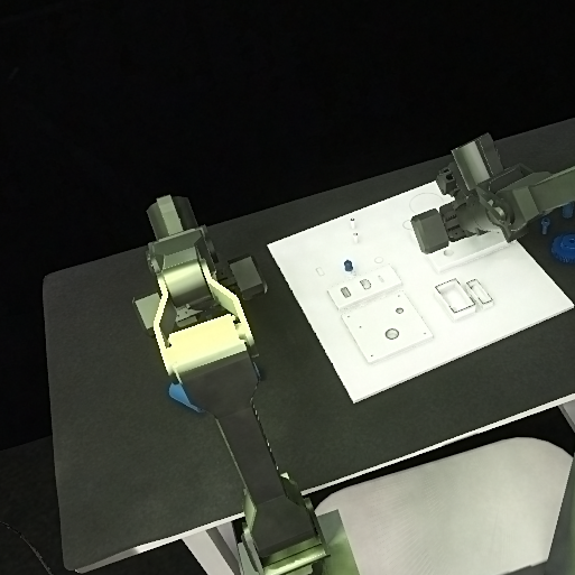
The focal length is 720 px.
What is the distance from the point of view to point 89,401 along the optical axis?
1151mm

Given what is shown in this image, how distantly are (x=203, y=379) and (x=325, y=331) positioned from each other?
0.504 metres

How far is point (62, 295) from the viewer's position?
1330mm

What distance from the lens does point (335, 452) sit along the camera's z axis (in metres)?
1.003

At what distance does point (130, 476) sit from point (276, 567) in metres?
0.311

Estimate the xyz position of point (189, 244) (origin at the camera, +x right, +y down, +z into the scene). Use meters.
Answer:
(-0.110, -0.047, 0.863)

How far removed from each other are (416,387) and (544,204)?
13.10 inches

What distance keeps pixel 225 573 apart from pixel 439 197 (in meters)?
0.980

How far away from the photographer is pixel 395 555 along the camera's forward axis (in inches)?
57.18

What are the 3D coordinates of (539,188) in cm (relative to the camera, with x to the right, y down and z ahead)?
(30.8, -12.0, 86.7)

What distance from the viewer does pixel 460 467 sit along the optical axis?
1561 millimetres

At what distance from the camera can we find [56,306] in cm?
131.3

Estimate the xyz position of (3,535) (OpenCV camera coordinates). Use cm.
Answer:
(-76.8, 68.1, 201.2)

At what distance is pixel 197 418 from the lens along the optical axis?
3.574 feet

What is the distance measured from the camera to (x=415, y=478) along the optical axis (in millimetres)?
1566

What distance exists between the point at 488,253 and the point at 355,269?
22.6cm

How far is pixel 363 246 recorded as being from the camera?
127.1 cm

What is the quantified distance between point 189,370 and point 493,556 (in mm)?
1023
